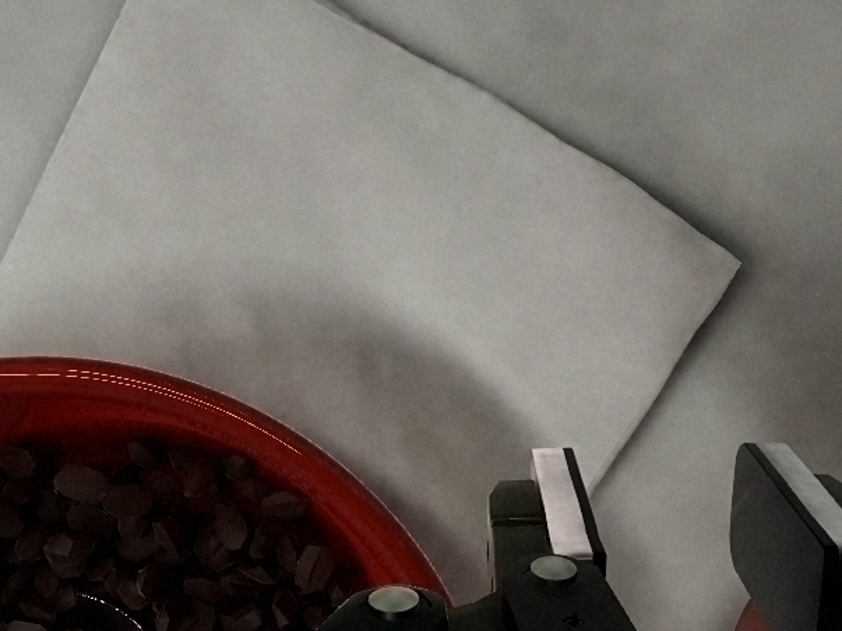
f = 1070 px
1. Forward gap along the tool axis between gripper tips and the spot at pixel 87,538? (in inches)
approx. 2.3in
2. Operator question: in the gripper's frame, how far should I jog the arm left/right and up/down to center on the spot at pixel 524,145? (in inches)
left: 0.6in, up: 1.8in
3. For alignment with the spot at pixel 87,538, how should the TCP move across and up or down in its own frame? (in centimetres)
left: 11.0cm, down: 3.5cm
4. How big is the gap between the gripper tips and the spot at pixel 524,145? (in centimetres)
approx. 9.7cm
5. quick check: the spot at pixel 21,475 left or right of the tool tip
left
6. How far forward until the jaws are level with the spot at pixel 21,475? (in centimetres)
approx. 6.6cm
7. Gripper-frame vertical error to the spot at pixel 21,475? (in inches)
down: 0.9in
